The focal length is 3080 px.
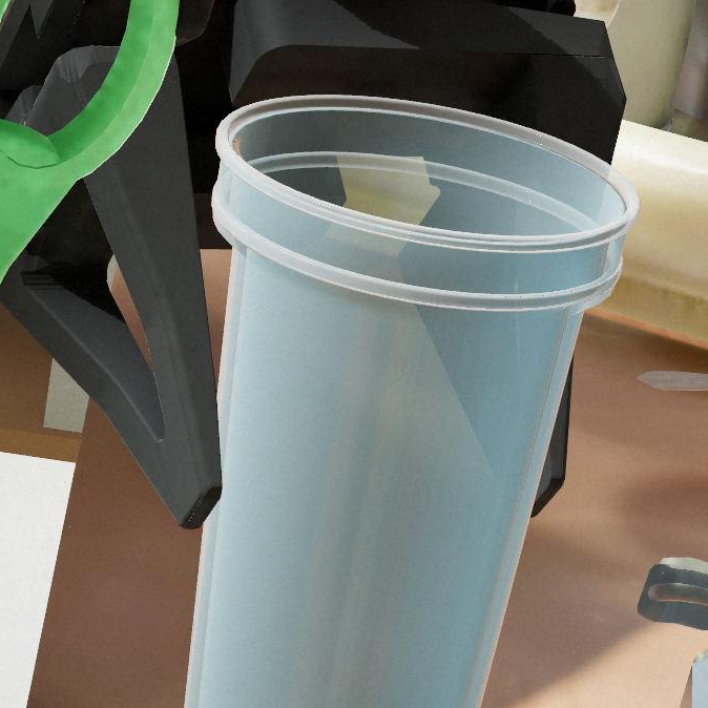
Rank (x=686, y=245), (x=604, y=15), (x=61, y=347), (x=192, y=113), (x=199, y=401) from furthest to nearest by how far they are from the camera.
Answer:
1. (x=604, y=15)
2. (x=686, y=245)
3. (x=192, y=113)
4. (x=61, y=347)
5. (x=199, y=401)

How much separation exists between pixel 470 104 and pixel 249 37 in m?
0.048

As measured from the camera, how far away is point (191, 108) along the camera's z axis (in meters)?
0.591

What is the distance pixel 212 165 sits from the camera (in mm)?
581

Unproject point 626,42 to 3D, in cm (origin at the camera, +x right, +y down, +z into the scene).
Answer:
(10.6, -12.1, 119.7)

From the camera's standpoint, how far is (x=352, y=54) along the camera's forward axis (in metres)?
0.547

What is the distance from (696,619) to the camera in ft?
2.142

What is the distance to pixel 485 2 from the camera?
22.36 inches

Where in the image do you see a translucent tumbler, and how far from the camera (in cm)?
[416, 384], 50.1 cm

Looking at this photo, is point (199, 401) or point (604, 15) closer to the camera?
point (199, 401)

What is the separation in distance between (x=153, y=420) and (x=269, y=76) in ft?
0.214

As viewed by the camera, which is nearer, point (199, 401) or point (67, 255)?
point (199, 401)

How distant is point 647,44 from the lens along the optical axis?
1.205m

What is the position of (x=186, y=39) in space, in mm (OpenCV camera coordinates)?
(-17, -33, 318)

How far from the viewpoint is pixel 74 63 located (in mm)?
522

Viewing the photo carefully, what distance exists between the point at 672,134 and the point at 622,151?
0.078 feet

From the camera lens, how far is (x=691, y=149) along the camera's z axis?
1.057 m

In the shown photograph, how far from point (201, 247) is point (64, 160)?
276 millimetres
